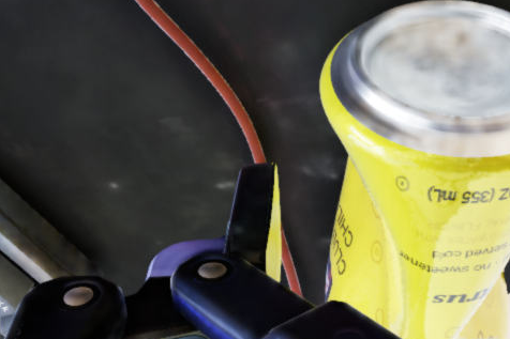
| the mouse cable up/down offset (gripper frame) | 14mm up. |
| tool tip to the mouse cable along axis | 60mm. |
| approach-axis distance from fingertips to the point at (219,94) | 77mm. |
| the point at (219,94) sideways distance from gripper | 67mm to the left. |
| the mouse cable lateral offset from jaws | 75mm to the left. |
